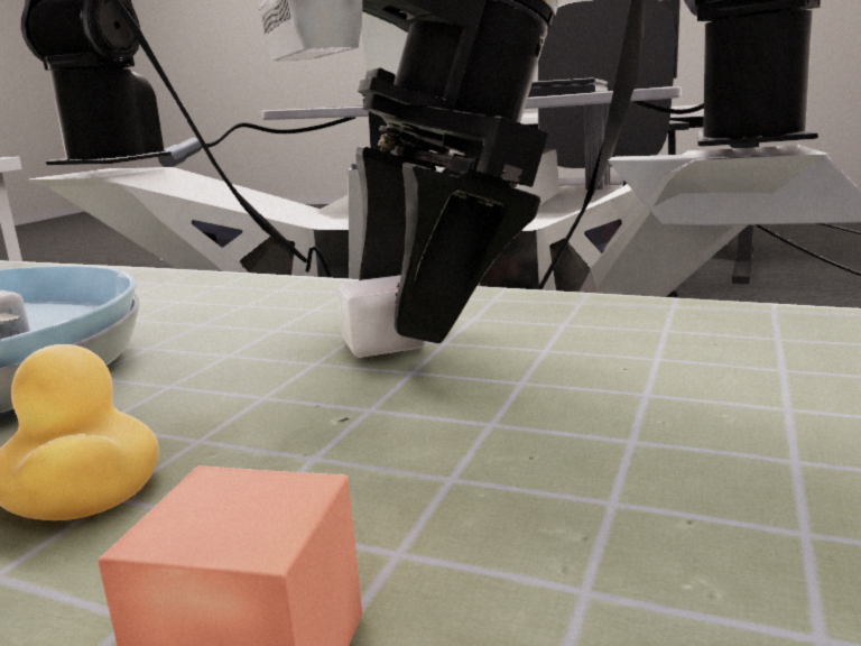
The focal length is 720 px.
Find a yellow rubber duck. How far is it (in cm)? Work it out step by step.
Location: (54, 445)
Opposite edges: (79, 346), (79, 517)
Size in the image = 517 − 346 = 171 px
Actual size ≈ 5.1 cm
Depth = focal length × actual size ÷ size in the image = 720 × 5.1 ÷ 171 = 21.5 cm
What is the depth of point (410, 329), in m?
0.30
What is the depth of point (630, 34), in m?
0.57
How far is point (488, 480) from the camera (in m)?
0.21
